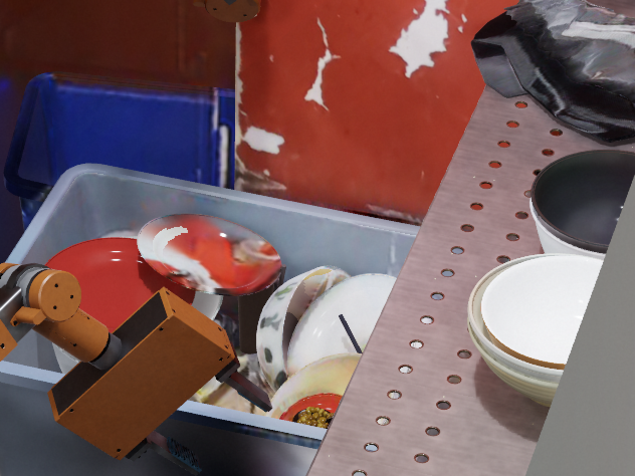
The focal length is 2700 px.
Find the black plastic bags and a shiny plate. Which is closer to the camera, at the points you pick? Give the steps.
Black plastic bags: at (600, 76), depth ~ 270.7 cm
Shiny plate: at (210, 240), depth ~ 332.1 cm
Comparison: 270.7 < 332.1
Closer: black plastic bags
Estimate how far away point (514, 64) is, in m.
2.731
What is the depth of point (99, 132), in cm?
373.7
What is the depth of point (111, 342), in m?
2.518
